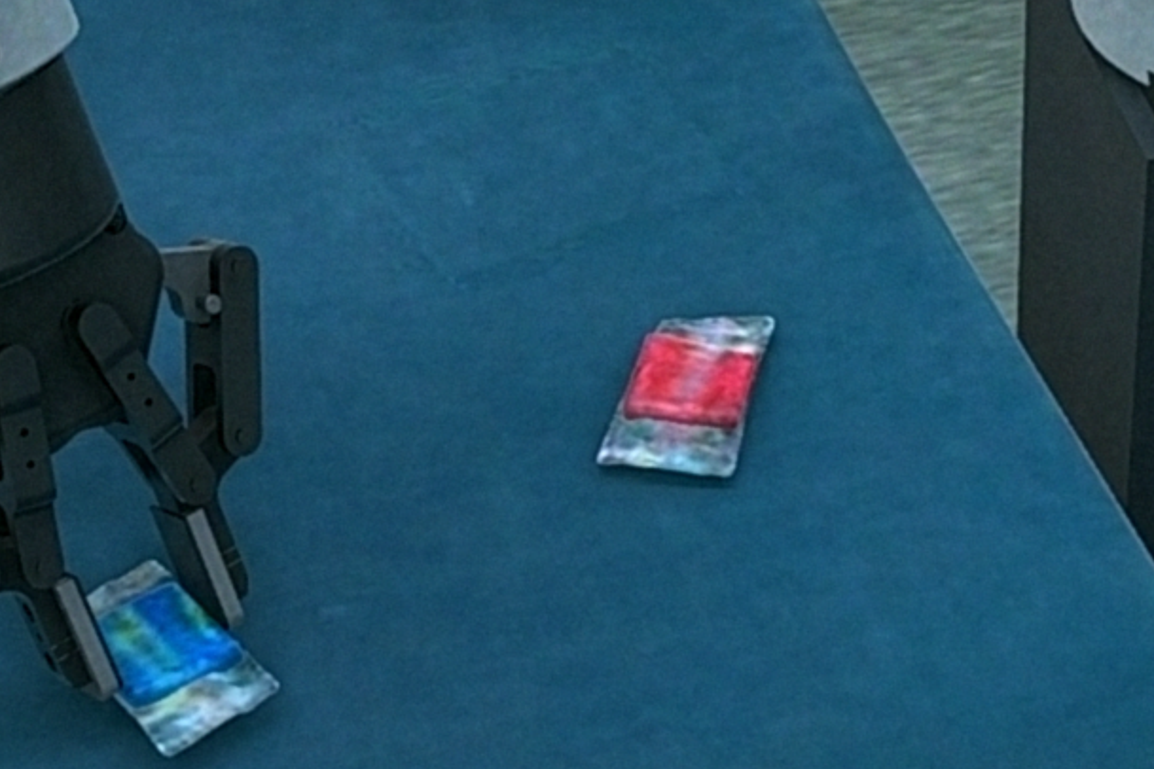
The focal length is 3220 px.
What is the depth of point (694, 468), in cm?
95.8
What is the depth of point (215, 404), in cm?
91.5
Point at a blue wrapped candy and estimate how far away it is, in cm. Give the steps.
Location: (165, 669)
Edges: (116, 698), (212, 618)
Size in pixels = sqrt((212 - 116)^2 + (698 - 618)^2) = 125 px
Real size: about 3.6 cm
Depth = focal length * real size / size in pixels = 3220 * 3.6 / 125 = 92.7 cm
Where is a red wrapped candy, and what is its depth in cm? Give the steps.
Location: (683, 357)
Edges: (631, 376), (746, 407)
Size in pixels = sqrt((746 - 631)^2 + (407 - 376)^2) = 119 px
Real size: about 3.7 cm
Depth = focal length * real size / size in pixels = 3220 * 3.7 / 119 = 100.1 cm
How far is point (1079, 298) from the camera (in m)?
1.181
